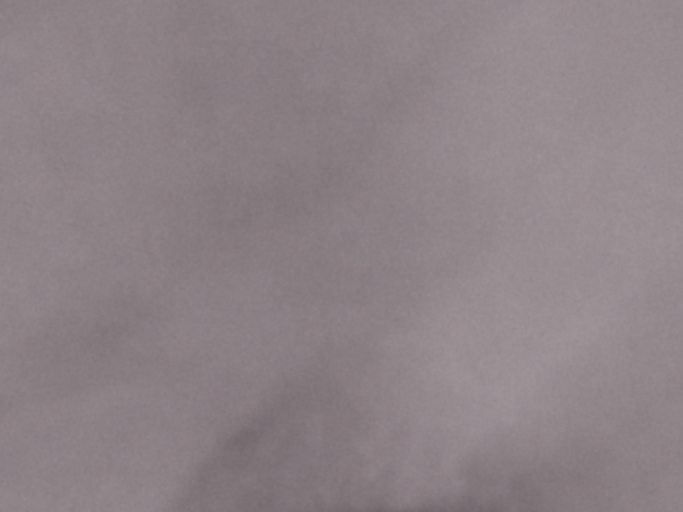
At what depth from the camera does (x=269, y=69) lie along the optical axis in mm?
241

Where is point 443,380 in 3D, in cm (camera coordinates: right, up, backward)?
(3.7, -4.6, -24.3)

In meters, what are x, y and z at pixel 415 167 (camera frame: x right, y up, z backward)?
(0.026, 0.029, -0.239)

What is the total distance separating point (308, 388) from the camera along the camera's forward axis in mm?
247

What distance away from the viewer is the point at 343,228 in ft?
0.795

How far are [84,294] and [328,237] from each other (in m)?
0.092

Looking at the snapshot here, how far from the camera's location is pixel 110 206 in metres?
0.248

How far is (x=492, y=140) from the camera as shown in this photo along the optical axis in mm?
236

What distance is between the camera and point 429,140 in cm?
23.8

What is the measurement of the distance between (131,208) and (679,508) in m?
0.227

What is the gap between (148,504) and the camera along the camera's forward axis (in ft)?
0.834

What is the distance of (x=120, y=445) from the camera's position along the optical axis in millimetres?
253

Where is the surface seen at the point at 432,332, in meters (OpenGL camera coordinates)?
(0.033, -0.028, -0.242)

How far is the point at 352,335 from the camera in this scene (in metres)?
0.244
